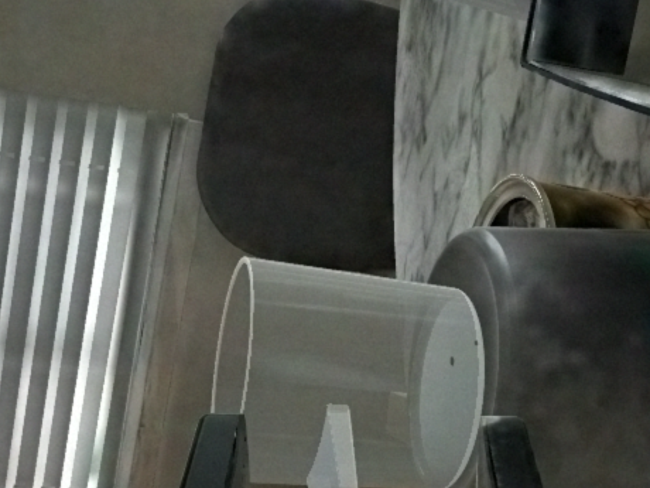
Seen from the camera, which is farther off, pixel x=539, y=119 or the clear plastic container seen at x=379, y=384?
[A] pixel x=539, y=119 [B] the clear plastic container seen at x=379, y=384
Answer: [A] pixel x=539, y=119
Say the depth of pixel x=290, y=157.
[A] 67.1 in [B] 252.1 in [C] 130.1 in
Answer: [A] 67.1 in
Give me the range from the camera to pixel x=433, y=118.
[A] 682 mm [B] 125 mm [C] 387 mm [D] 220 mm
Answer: [A] 682 mm
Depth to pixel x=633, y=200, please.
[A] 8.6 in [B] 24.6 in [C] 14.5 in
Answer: [C] 14.5 in
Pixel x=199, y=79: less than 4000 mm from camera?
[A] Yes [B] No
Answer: [A] Yes
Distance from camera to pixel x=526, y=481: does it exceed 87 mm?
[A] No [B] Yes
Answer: [B] Yes
